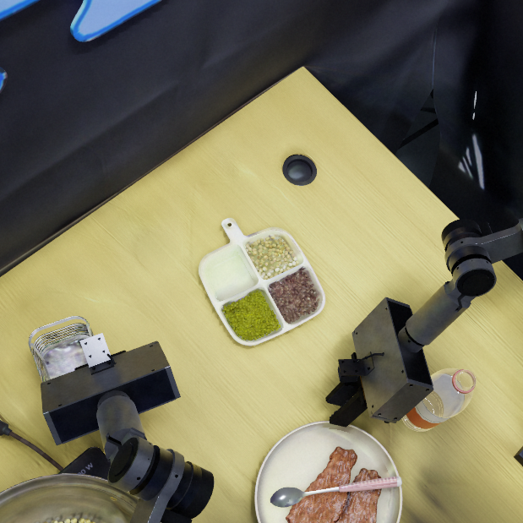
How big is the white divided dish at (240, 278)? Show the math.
Actual size ≈ 20.7 cm
Edge pixels: (228, 217), (285, 331)
Size in the image = √((285 − 228)² + (331 − 217)²) = 127 px
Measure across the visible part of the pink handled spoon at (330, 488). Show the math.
Actual size ≈ 18.6 cm
Edge pixels: (270, 500), (397, 476)
Size in the image = √((397 − 270)² + (500 − 476)²) = 129 px
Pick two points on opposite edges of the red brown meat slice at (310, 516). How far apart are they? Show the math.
Actual size ≈ 8.0 cm
Edge pixels: (285, 519), (342, 514)
Size in the image = √((342 − 285)² + (519 − 514)²) = 57 px
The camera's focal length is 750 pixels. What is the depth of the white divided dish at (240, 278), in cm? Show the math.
Depth = focal length × actual size / size in the image = 750 × 20.7 / 127 = 122.2 cm
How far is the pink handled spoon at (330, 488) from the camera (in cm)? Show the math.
Depth = focal length × actual size / size in the image = 750 × 18.6 / 129 = 108.1 cm
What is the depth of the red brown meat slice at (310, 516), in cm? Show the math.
Depth = focal length × actual size / size in the image = 750 × 8.0 / 57 = 105.3 cm
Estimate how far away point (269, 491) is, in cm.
108.0
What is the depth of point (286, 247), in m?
1.219
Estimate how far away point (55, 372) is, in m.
1.047
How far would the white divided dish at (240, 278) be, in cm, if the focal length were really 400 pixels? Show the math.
Depth = focal length × actual size / size in the image = 400 × 20.7 / 127 = 65.2 cm
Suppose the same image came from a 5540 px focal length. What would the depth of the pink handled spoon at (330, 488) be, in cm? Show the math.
Depth = focal length × actual size / size in the image = 5540 × 18.6 / 129 = 798.8 cm
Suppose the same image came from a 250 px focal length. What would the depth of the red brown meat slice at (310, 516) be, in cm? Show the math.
Depth = focal length × actual size / size in the image = 250 × 8.0 / 57 = 35.1 cm
